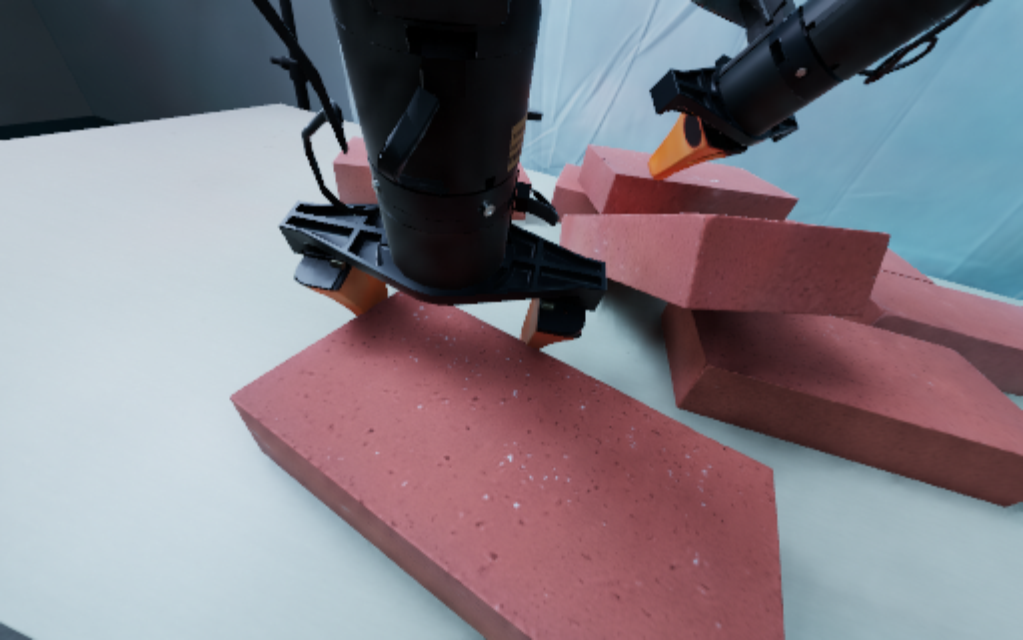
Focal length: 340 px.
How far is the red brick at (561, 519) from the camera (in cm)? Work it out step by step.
True span ~ 23.9 cm
Opposite edges: (270, 370), (784, 633)
Span in the image = sqrt((784 - 270)**2 + (633 - 370)**2) = 577 px
Depth = focal length * true span / span in the image = 340 * 23.9 / 577 = 14.1 cm
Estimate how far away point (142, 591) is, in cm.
14.0
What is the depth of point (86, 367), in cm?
20.9
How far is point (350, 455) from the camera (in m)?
0.145
